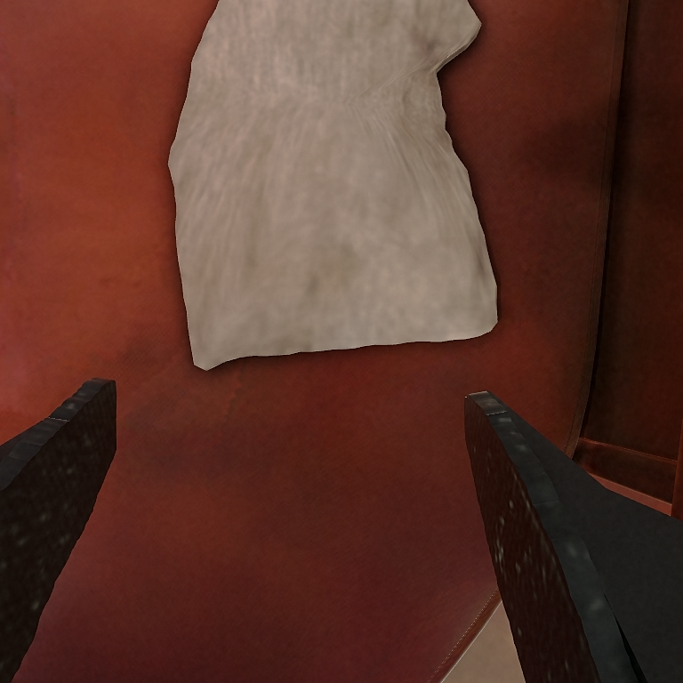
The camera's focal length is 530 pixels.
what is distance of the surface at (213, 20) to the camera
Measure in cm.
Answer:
23.4 cm
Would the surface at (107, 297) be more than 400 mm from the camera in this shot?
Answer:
no
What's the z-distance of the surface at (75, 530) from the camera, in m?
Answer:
0.068 m
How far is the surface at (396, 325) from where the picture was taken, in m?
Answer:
0.229 m
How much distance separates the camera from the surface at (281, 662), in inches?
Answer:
9.0 in
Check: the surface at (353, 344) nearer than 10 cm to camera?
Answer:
no
